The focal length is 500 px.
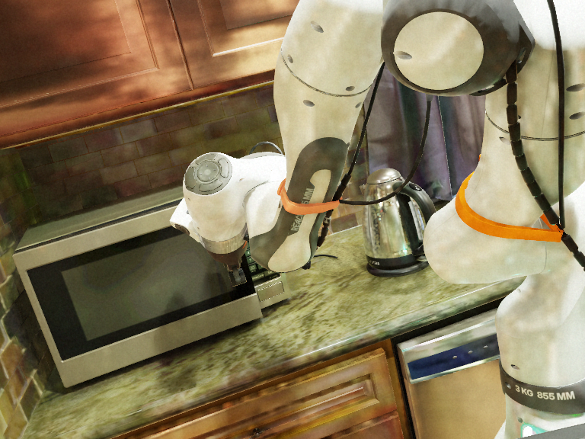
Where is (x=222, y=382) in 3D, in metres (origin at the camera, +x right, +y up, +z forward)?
(-0.129, -0.298, 0.909)

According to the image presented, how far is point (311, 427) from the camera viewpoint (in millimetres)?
982

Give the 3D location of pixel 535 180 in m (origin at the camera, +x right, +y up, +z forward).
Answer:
(0.243, 0.039, 0.507)

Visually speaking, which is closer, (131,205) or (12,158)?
(131,205)

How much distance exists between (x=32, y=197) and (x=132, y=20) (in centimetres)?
62.4

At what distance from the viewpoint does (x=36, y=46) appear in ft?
3.116

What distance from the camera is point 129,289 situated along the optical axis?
99.3 cm

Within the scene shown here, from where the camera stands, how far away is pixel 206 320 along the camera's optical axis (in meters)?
1.053

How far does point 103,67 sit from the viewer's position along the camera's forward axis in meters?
0.990

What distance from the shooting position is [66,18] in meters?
0.954

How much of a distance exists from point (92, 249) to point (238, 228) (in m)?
0.353

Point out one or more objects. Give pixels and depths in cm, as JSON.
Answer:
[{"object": "kettle stand", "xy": [389, 273], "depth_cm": 117.4}]

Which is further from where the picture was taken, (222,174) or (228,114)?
(228,114)

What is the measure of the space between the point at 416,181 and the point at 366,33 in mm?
1200

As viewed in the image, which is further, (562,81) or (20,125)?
(20,125)

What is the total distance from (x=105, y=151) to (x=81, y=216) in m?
0.299

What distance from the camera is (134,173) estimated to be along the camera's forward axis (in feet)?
4.671

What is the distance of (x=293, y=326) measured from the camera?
3.444 ft
